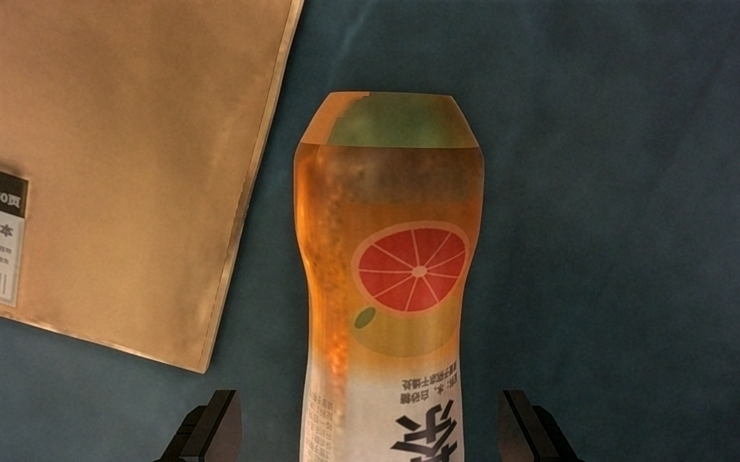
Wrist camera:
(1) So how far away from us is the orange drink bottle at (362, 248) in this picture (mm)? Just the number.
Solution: 165
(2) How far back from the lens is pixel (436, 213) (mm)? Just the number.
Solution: 163
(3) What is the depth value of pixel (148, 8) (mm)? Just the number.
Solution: 199
